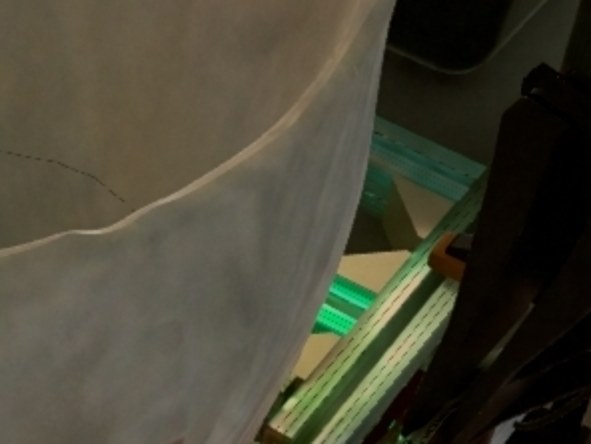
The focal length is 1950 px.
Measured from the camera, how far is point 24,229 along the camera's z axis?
0.605m

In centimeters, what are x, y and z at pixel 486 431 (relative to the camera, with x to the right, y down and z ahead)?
(6.5, 7.2, 67.3)

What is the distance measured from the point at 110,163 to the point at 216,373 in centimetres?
16.6

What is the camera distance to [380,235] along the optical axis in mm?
1063

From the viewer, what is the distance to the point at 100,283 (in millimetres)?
378

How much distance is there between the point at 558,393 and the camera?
2.233ft

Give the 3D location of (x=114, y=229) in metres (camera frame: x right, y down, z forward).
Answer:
(-0.035, 0.001, 0.377)

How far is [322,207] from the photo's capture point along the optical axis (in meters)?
0.446

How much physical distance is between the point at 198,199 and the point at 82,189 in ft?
0.664

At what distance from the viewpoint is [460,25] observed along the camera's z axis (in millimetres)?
1124

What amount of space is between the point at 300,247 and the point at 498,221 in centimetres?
21.7

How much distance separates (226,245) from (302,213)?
33mm

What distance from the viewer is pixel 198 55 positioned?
1.786ft

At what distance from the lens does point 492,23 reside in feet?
3.702

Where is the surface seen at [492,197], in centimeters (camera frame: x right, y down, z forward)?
(6.5, -0.8, 64.7)

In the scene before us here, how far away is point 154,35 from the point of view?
55.6 centimetres
